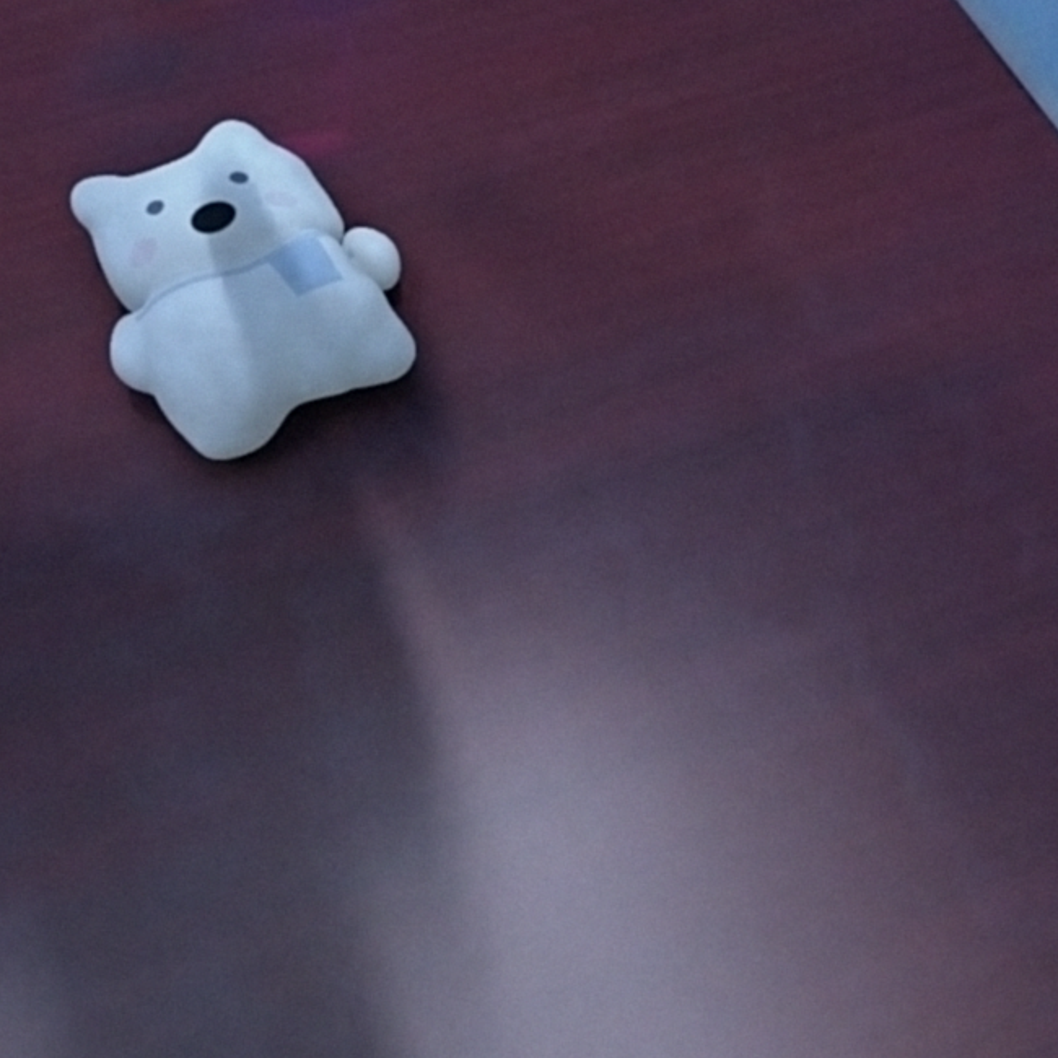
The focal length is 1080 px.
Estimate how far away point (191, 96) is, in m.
0.267
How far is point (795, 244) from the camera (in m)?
0.254
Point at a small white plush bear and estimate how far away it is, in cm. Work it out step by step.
Pixel: (231, 316)
Endpoints: (112, 338), (374, 229)
Apparent span = √((374 - 112)² + (338 - 229)²) = 284 px
Physical span ≈ 5.8 cm
Distance from the camera = focal length · physical span / apparent span = 1080 · 5.8 / 284 = 22.1 cm
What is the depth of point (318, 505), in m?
0.220
